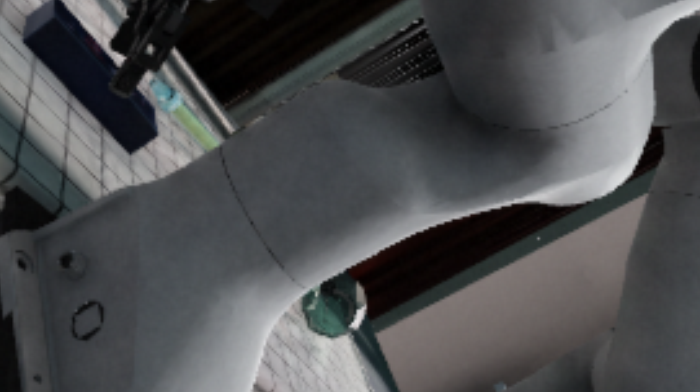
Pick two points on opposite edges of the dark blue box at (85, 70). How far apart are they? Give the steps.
Real span ~ 16.6 cm
Opposite edges: (33, 11), (149, 141)
Span in the image = sqrt((149 - 33)**2 + (141 - 11)**2) = 174 px
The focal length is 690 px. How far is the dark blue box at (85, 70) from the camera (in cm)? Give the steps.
Depth = focal length * real span / span in the image = 690 * 16.6 / 174 = 65.8 cm
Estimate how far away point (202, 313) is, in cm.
38.6
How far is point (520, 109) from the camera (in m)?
0.375
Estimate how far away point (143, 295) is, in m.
0.380
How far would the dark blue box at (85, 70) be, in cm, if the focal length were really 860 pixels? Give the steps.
Depth = focal length * real span / span in the image = 860 * 16.6 / 174 = 82.0 cm
